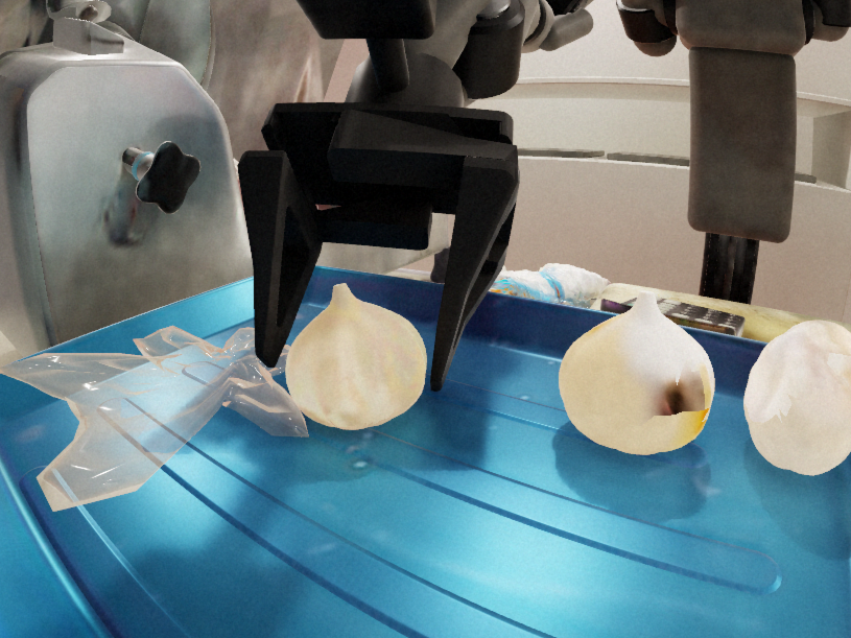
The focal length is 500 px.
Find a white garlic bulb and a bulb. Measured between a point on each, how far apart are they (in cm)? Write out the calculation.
White garlic bulb: pixel (348, 348), depth ≈ 14.7 cm
Bulb: pixel (663, 380), depth ≈ 11.7 cm
Offset in the image plane ≈ 8.5 cm
Depth offset = 14.7 - 11.7 = 3.0 cm
Straight-line distance = √(offset in the image plane² + depth offset²) = √(8.5² + 3.0²) = 9.0 cm
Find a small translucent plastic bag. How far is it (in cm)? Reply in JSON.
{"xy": [145, 398], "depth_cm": 16.8}
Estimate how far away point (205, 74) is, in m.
0.490
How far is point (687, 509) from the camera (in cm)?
10.8
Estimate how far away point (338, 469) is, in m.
0.141
